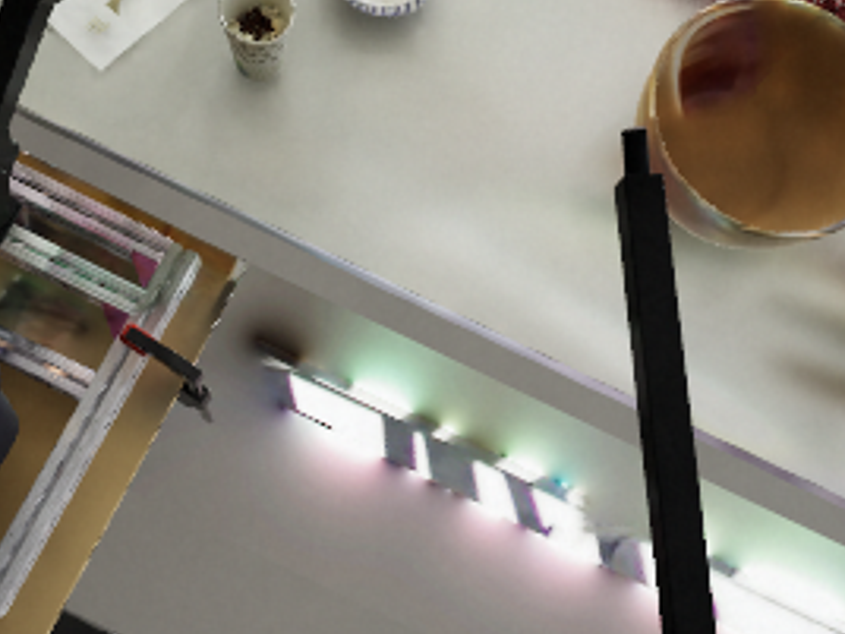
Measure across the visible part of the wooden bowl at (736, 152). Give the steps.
True size: about 30.6 cm
Opposite edges: (729, 0), (810, 240)
Apparent size = sqrt((810 - 729)^2 + (240 - 0)^2) = 253 px
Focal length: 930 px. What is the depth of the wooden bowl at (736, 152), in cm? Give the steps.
Distance = focal length * true size / apparent size = 930 * 30.6 / 253 = 112.5 cm
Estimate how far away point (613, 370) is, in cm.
115.4
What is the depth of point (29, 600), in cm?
113.1
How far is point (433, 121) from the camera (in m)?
1.198
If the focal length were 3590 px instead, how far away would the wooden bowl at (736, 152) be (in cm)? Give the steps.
Distance = focal length * true size / apparent size = 3590 * 30.6 / 253 = 434.2 cm
